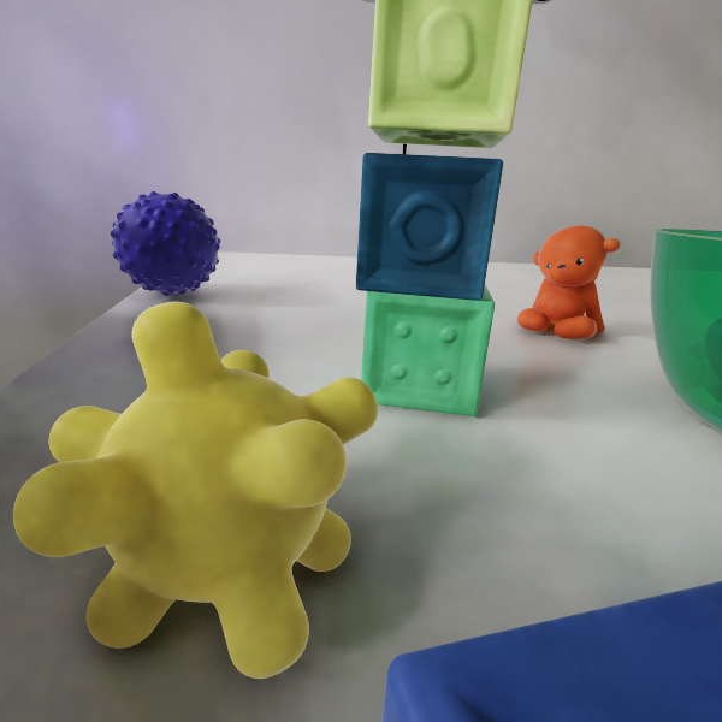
Verify: the dark blue cube @ 421,236 has smaller depth from the camera than the spot at pixel 509,382. yes
Determine whether the green cube @ 408,362 is positioned farther from the camera than the orange toy @ 569,252. no
Please estimate how far the dark blue cube @ 421,236 lies from the purple ball @ 154,243. No need to be exact. 0.25 metres
How far into the scene is the yellow toy @ 196,524, counting from the camera? No need to be exact. 0.08 metres
Distance of the purple ball @ 154,243 from the lens? No need to be exact. 0.35 metres
So how far away from us is the spot at pixel 107,314 in this picture? No need to be exact. 0.33 metres
